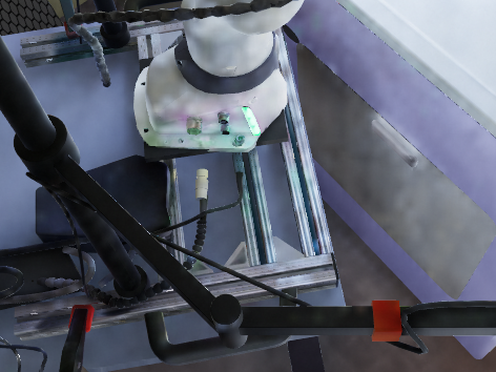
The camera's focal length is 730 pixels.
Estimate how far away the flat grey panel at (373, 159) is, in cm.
143.7
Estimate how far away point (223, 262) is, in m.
1.05
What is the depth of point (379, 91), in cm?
126.1
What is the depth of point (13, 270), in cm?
101.1
